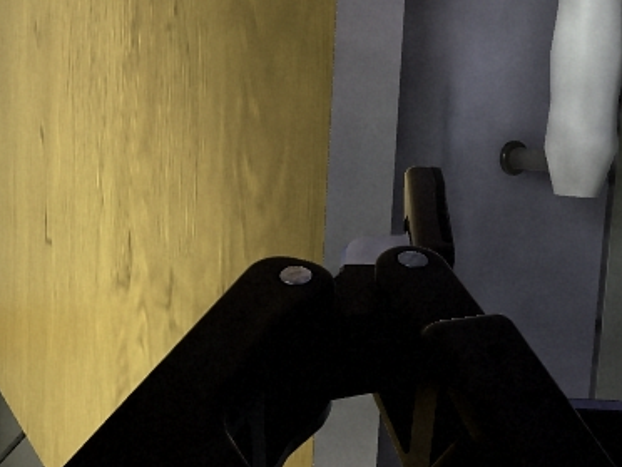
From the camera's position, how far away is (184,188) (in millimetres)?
346

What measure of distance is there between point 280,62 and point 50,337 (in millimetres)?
378

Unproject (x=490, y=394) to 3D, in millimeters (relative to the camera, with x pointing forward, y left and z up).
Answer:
(88, -21, -18)

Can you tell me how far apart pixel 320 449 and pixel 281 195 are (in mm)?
85

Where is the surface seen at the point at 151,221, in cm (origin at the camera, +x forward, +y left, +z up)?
(38.5, 7.7, 0.6)

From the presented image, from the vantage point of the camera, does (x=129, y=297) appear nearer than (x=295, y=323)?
No

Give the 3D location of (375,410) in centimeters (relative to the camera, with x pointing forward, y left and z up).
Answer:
(26.4, -2.2, -6.0)

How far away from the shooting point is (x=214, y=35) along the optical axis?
315 millimetres

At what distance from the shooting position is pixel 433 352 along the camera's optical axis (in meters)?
0.100

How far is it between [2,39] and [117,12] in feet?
1.153

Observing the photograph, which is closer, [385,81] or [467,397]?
[467,397]

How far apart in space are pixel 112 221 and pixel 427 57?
0.225m

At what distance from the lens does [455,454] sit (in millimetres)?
91

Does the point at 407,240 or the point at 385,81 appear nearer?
the point at 407,240

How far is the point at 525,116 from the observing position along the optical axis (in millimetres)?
311

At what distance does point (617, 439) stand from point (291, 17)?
0.199 meters

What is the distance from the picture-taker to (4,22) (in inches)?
28.27

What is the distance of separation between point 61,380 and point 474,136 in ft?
1.215

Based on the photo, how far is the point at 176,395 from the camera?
0.312 ft

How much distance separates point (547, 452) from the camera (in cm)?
8.0

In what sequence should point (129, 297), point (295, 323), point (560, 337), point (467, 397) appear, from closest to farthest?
point (467, 397) → point (295, 323) → point (560, 337) → point (129, 297)

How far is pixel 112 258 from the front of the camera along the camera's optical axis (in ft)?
1.447

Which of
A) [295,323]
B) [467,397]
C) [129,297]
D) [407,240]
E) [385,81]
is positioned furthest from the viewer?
[129,297]
